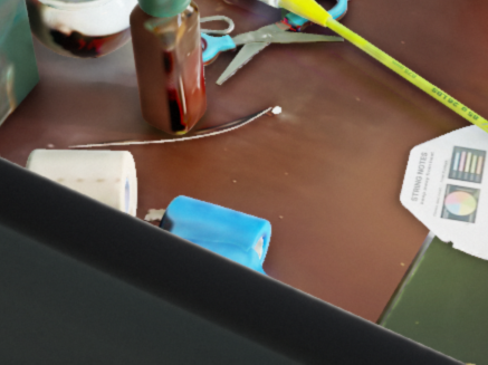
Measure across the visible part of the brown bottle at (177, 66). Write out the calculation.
Actual size ≈ 4.5 cm
Edges: (136, 70), (202, 65)
Size in the image = √((202 − 136)² + (70 − 65)²) = 66 px
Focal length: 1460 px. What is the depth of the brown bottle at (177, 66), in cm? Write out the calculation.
Depth = focal length × actual size / size in the image = 1460 × 4.5 / 66 = 99.5 cm
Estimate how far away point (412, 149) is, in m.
1.00
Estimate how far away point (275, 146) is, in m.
1.01
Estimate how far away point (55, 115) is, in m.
1.03
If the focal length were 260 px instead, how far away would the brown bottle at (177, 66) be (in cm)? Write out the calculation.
Depth = focal length × actual size / size in the image = 260 × 4.5 / 66 = 17.7 cm
